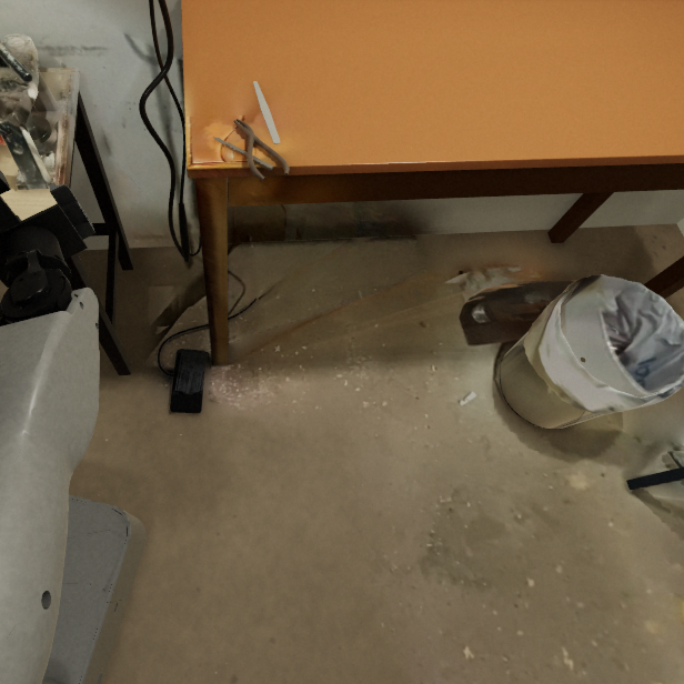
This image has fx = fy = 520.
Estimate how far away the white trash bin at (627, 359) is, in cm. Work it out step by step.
True span ≈ 29.7 cm
Edges: (573, 282), (609, 413)
Apparent span = √((609 − 573)² + (413 − 282)²) = 136 px
Depth = focal length × true span / apparent span = 520 × 29.7 / 136 = 113.6 cm
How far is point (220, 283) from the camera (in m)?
1.00
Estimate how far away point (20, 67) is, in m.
0.65
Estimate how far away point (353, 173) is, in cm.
76.4
